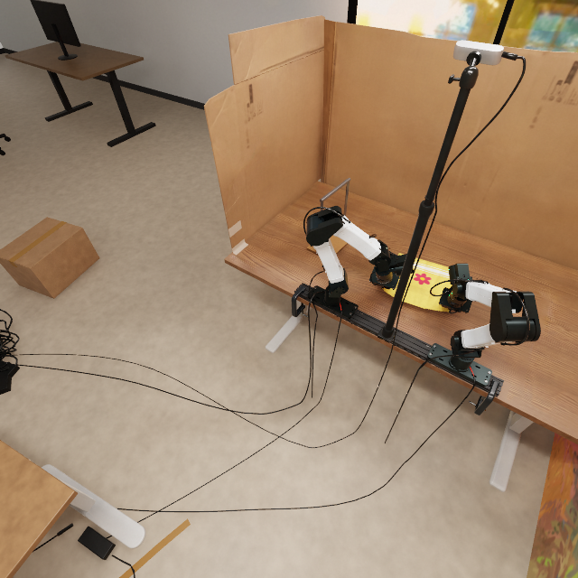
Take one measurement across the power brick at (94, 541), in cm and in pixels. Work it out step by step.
Actual size ≈ 15.2 cm
Edge pixels: (83, 532), (110, 553)
Apparent size = √((110 - 83)² + (553 - 532)²) = 34 px
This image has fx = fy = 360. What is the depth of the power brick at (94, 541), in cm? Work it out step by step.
Depth = focal length · actual size / apparent size = 360 · 15.2 / 34 = 160.9 cm
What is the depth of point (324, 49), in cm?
164.2
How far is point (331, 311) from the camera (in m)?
1.414
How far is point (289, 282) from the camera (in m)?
1.546
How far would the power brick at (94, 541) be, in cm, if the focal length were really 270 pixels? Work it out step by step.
Depth = focal length · actual size / apparent size = 270 · 15.2 / 34 = 120.7 cm
